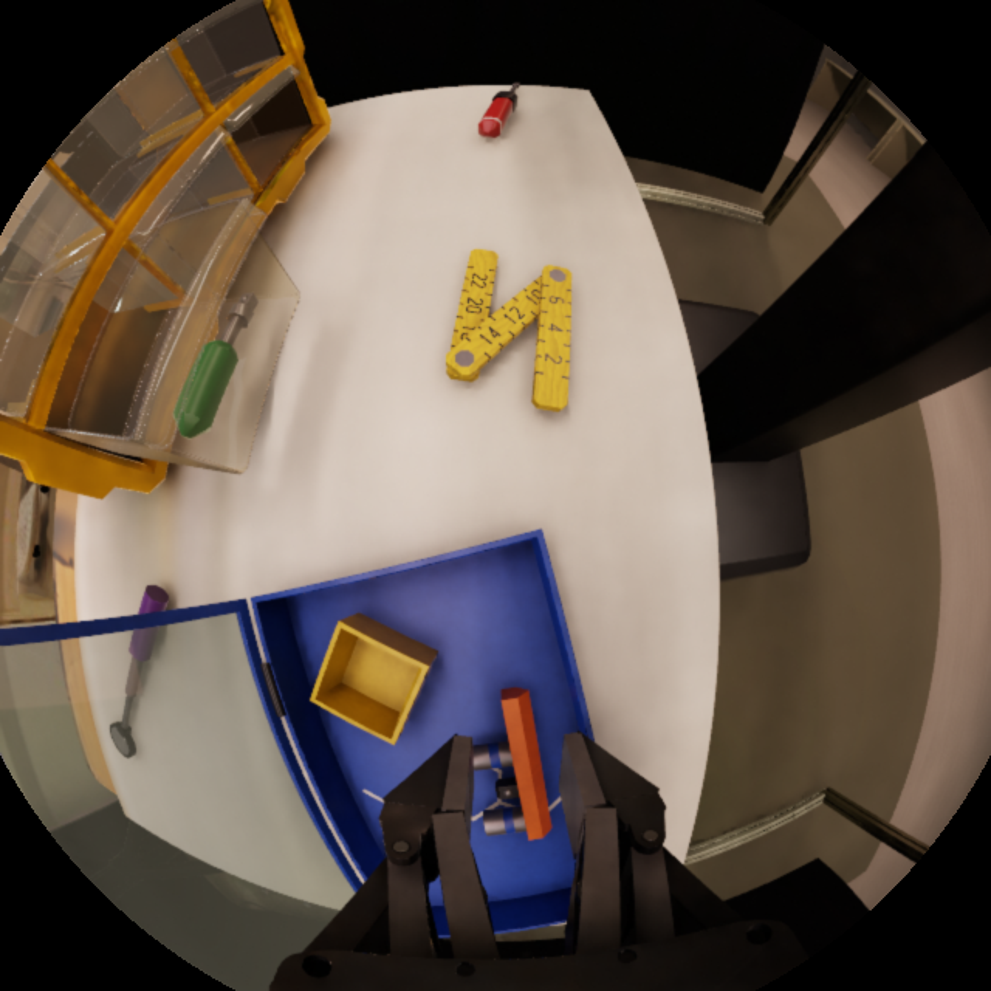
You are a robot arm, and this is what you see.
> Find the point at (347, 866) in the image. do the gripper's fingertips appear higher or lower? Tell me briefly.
In the image, the gripper's fingertips appear higher than the point at (347, 866).
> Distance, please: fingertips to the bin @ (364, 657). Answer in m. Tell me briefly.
0.101 metres, roughly.
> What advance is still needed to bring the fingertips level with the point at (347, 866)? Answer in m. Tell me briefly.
Around 0.017 metres to go.
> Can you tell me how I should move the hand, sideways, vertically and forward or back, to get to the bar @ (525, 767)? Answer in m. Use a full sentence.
It's 0.007 metres to the right, 0.040 metres down and 0.045 metres forward.
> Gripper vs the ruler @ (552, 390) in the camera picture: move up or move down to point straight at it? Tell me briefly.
Up, in the camera frame.
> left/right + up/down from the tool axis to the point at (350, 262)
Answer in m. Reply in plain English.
0.109 metres to the left and 0.257 metres up in the gripper's frame.
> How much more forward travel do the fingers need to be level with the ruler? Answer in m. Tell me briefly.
Something like 0.081 metres.
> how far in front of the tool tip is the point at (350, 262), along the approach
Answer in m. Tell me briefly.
Roughly 0.112 metres ahead of the tips.
